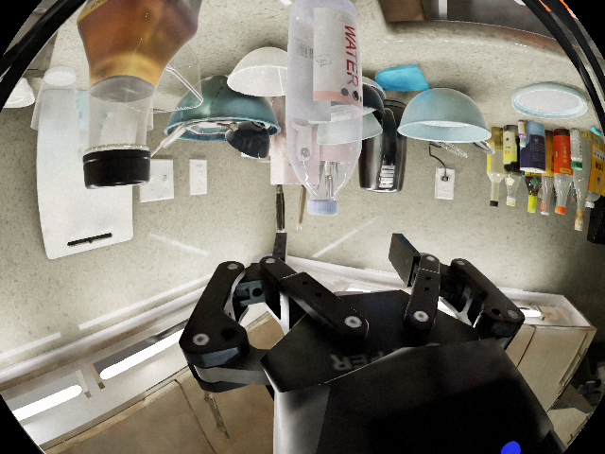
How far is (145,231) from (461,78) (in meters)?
0.835

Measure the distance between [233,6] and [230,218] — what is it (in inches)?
29.14

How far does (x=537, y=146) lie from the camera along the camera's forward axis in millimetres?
398

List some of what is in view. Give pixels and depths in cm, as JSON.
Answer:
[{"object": "water bottle", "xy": [327, 54], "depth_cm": 18.2}, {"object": "light blue bowl", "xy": [434, 111], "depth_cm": 35.9}, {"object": "light blue round lid", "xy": [527, 103], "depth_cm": 30.6}, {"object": "shallow blue container", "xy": [398, 78], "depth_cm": 37.8}]

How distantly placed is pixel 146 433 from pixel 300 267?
0.929 m

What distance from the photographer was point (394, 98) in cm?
50.9

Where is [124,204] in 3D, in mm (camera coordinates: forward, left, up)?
(477, 445, 55)

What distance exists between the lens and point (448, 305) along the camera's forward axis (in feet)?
0.382

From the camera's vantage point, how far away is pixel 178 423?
12.98 inches

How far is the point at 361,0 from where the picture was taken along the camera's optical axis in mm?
176

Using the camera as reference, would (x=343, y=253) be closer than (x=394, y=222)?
No

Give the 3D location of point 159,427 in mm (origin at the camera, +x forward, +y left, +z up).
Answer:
(287, 282, -395)

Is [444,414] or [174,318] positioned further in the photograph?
[174,318]

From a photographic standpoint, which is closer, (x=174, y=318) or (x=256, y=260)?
(x=256, y=260)

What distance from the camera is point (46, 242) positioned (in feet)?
0.999

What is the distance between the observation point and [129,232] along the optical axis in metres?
0.510

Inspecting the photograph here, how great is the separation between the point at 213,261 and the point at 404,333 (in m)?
0.820

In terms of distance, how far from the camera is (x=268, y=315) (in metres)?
0.633
